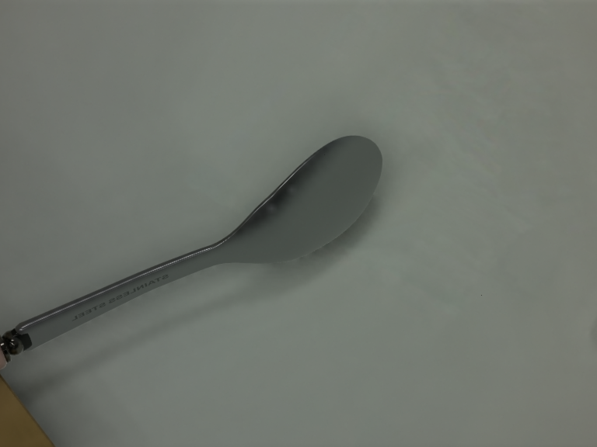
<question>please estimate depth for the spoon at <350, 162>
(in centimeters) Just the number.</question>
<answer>43.4</answer>
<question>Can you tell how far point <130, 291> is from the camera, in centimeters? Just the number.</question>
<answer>42.6</answer>
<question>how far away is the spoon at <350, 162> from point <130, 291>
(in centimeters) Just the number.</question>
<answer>5.5</answer>
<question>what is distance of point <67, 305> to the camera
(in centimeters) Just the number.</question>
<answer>42.2</answer>
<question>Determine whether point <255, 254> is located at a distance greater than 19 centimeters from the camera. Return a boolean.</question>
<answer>true</answer>
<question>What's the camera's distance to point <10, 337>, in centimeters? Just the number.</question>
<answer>41.9</answer>
